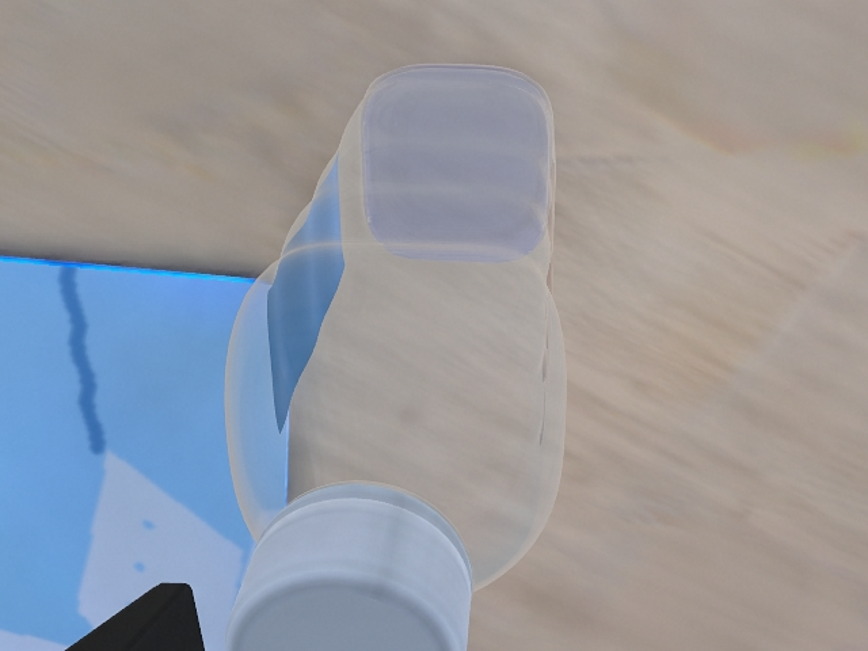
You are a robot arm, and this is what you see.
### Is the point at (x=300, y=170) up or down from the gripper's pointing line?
down

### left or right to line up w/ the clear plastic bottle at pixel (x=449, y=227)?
left

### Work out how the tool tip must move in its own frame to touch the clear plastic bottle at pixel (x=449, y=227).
2.3 cm left / 1.0 cm down / 11.6 cm forward

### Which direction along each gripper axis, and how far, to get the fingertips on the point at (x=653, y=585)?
3.5 cm right / 20.6 cm down / 23.5 cm forward

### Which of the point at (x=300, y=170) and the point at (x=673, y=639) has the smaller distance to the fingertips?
the point at (x=300, y=170)

